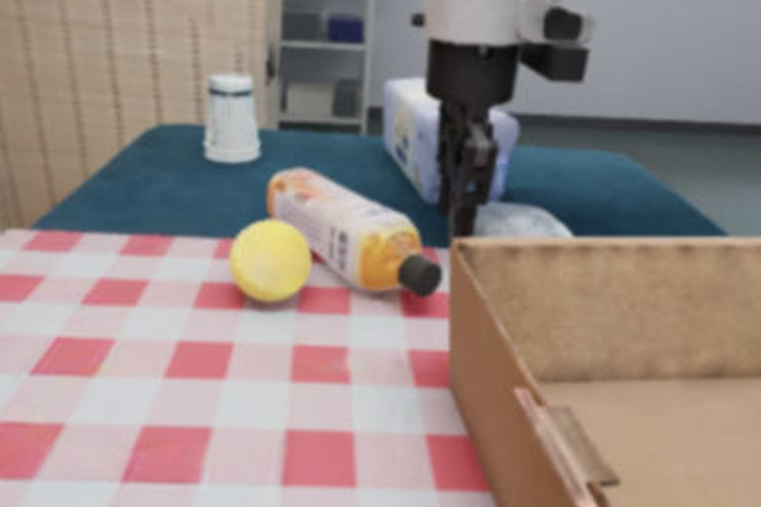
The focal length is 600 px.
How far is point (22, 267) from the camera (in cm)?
49.6
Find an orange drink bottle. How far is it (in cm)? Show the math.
Position in the image: (320, 217)
Endpoints: (325, 260), (356, 194)
Apparent span = sqrt((356 - 325)^2 + (260 - 194)^2) = 73 px
True span: about 6.4 cm
Depth = focal length * true span / apparent span = 600 * 6.4 / 73 = 52.6 cm
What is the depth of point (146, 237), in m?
0.558
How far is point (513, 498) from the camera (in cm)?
27.2
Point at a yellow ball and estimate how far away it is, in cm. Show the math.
Position in the image: (282, 259)
Endpoints: (229, 261), (311, 261)
Apparent span = 311 - 229 = 82 px
True span: about 6.1 cm
Depth = focal length * true span / apparent span = 600 * 6.1 / 82 = 44.6 cm
